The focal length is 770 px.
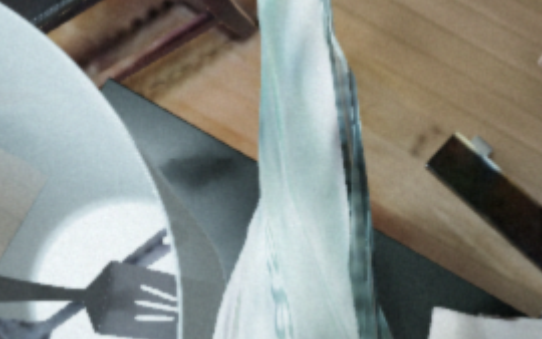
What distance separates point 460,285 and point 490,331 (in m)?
0.081

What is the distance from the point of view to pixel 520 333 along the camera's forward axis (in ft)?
1.728

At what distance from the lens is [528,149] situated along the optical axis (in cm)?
137.8

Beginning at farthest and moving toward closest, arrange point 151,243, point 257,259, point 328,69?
point 151,243 → point 257,259 → point 328,69

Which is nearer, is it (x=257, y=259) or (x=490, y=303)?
(x=257, y=259)

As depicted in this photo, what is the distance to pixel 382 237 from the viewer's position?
61.9 centimetres

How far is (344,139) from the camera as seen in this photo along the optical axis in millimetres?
66

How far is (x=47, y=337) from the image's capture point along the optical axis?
1.672 feet

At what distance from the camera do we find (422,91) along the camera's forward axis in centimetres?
140.8

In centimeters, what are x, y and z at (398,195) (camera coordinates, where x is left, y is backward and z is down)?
(-23.0, -137.9, 4.8)

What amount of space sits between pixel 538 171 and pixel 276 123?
1355 millimetres

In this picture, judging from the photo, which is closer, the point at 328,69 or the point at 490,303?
the point at 328,69

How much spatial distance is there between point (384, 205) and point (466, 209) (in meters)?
0.148

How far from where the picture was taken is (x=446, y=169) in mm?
1294

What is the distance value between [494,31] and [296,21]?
1.413 m

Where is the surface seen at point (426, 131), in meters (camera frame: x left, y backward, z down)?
(-0.282, -1.395, -0.068)

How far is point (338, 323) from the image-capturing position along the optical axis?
0.090 m
